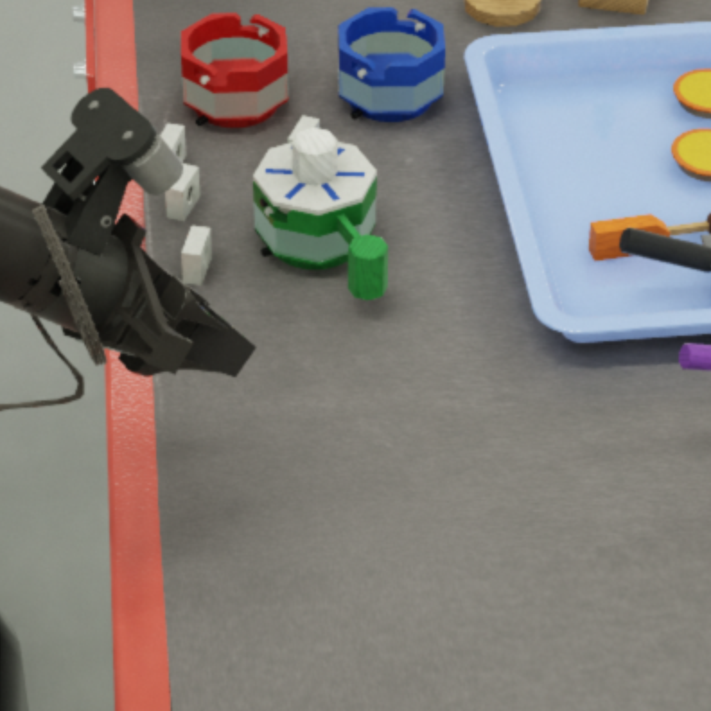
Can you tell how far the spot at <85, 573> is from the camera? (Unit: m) 2.39
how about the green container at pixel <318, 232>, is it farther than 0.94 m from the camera yes
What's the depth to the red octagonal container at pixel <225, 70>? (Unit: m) 1.66
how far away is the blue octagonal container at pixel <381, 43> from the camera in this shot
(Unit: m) 1.67
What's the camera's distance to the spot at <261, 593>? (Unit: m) 1.29
